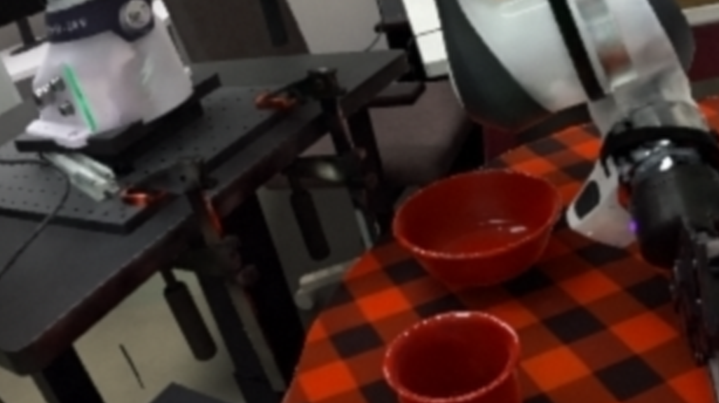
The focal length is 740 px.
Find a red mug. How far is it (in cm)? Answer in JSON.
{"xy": [462, 387], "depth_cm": 54.7}
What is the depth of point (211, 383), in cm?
186.5
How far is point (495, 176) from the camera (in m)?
0.744
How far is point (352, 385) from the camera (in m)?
0.599
